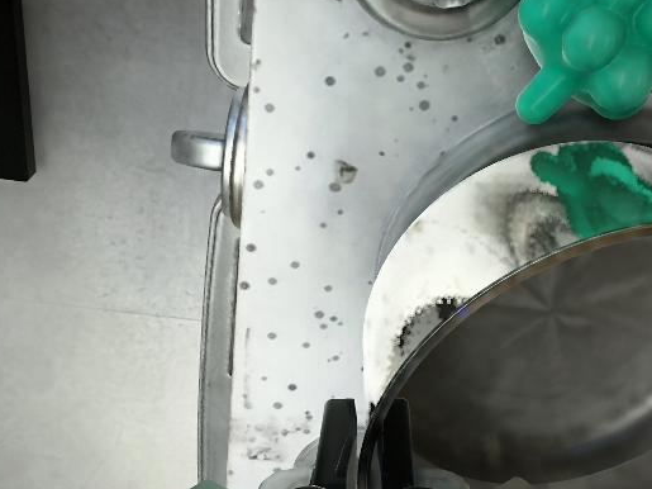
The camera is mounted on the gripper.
Lining up with the oven knob at pixel <189, 147> — what's the left/right and up/down move for the gripper (cm)?
=> Move 6.5 cm to the left and 5.5 cm up to align with the oven knob at pixel <189, 147>.
Report the distance the oven knob at pixel <189, 147> lies ahead of the fingertips along the gripper's heading. In cm, please.
=> 9.0 cm along the approach axis.
